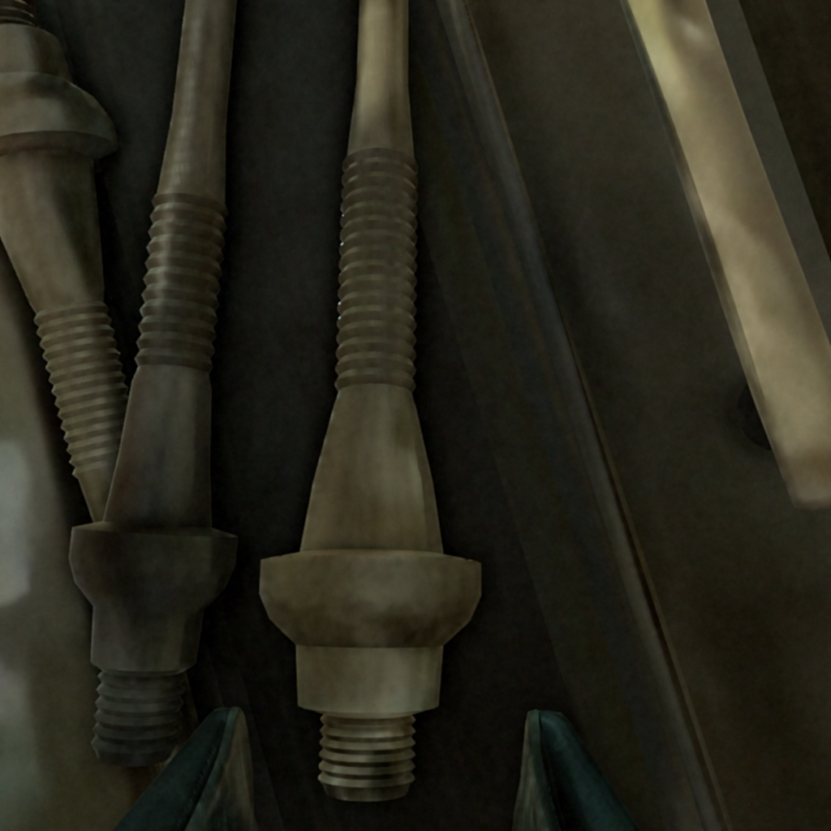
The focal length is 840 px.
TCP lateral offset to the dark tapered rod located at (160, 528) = 28 mm to the left
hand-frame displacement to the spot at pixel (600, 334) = 32 mm to the right, then 26 mm up, then 56 mm forward
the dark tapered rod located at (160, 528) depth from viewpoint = 105 mm
